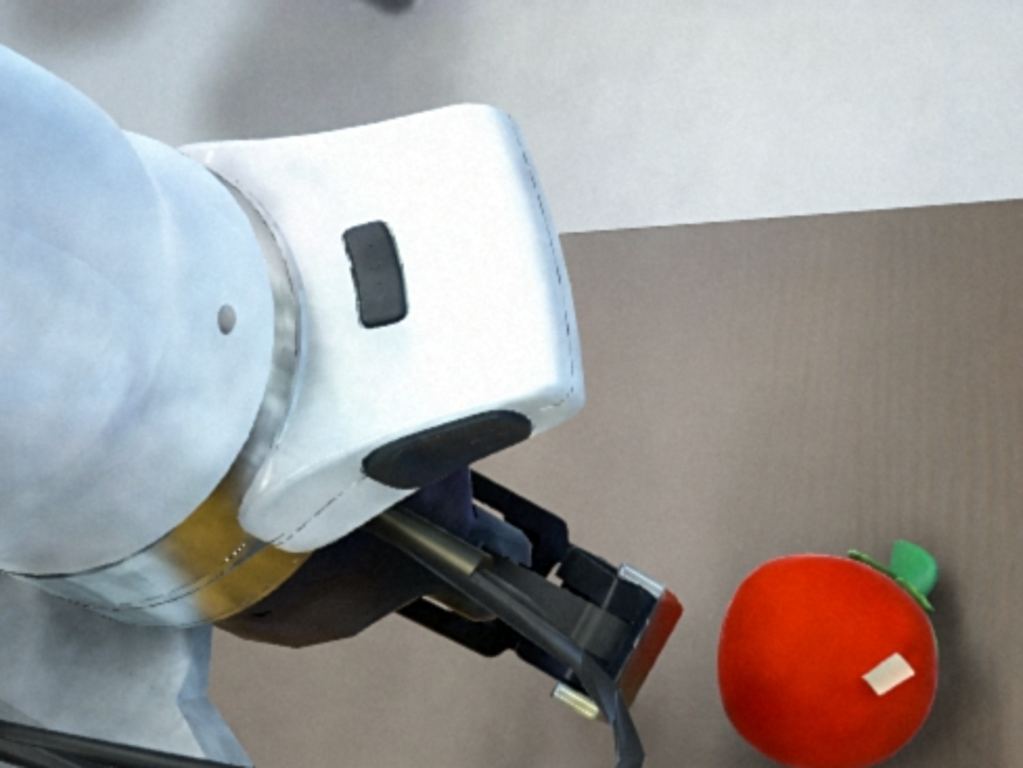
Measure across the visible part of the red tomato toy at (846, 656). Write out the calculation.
True size ≈ 5.0 cm
Endpoints: (718, 656), (936, 656)
Size in pixels = 936 − 718 = 218 px
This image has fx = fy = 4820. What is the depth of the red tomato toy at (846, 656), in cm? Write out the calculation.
Depth = focal length × true size / size in pixels = 4820 × 5.0 / 218 = 110.6 cm
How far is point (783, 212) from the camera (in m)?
2.031
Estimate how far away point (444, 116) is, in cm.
93.4
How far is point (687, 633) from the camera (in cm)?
116.3
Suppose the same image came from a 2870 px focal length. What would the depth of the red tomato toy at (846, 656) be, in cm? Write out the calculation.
Depth = focal length × true size / size in pixels = 2870 × 5.0 / 218 = 65.8 cm
